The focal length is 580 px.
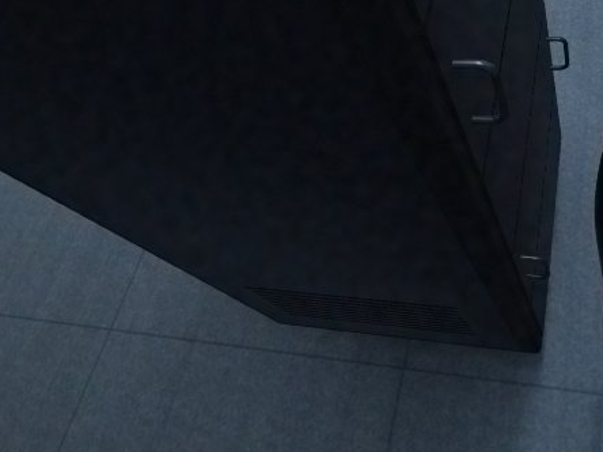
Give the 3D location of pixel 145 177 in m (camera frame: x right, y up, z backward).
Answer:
(-0.119, 0.043, -0.530)

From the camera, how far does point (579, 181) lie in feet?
3.13

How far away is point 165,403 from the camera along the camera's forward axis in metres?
1.15

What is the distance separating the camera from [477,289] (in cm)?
59.4

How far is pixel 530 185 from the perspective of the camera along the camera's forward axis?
0.63m

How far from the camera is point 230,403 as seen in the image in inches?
43.06

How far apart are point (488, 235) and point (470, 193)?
77 millimetres

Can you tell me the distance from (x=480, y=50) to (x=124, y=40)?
0.22 meters

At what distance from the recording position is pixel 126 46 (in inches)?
13.57

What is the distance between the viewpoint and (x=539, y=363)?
2.857ft

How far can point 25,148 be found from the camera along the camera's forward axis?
1.769 feet

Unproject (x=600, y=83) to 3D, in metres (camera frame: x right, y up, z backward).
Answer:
(0.574, 0.275, -1.008)

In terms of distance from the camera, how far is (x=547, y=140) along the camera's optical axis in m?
0.76

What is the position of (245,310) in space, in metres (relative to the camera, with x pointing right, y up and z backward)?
(-0.087, -0.150, -1.160)
